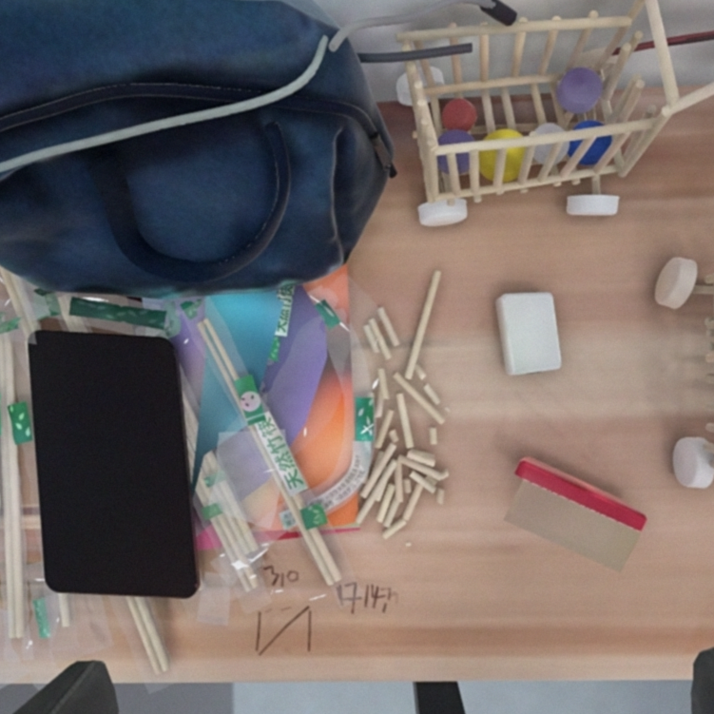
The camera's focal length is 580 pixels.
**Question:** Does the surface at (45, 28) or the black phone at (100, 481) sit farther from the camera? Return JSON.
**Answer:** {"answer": "black phone at (100, 481)"}

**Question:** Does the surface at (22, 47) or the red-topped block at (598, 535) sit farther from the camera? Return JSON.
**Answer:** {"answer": "red-topped block at (598, 535)"}

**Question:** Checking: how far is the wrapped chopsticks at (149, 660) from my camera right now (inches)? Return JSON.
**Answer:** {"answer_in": 15.0}

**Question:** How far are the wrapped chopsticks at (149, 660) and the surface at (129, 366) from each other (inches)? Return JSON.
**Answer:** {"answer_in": 7.6}

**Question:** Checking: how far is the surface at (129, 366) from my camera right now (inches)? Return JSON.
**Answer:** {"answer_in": 14.9}

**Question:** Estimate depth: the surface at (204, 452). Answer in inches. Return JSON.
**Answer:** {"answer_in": 15.0}

